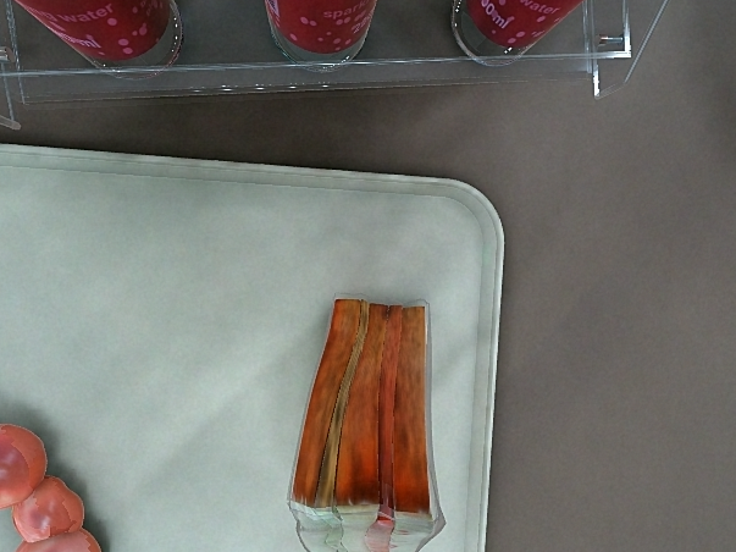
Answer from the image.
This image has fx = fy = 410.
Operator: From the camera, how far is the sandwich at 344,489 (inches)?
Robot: The distance from the camera to the sandwich at 344,489 is 4.6 inches.
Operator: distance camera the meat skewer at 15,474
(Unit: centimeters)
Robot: The estimated depth of the meat skewer at 15,474 from the camera is 18.5 centimeters.
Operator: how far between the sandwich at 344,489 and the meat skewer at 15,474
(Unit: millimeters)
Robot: The direct distance between the sandwich at 344,489 and the meat skewer at 15,474 works out to 163 millimeters.
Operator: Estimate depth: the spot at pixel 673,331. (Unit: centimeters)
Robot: Looking through the camera, the spot at pixel 673,331 is about 25.7 centimeters away.
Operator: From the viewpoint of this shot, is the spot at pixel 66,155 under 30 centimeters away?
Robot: Yes
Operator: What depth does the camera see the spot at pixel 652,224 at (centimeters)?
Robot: Along the camera's viewing axis, the spot at pixel 652,224 is 24.9 centimeters out.
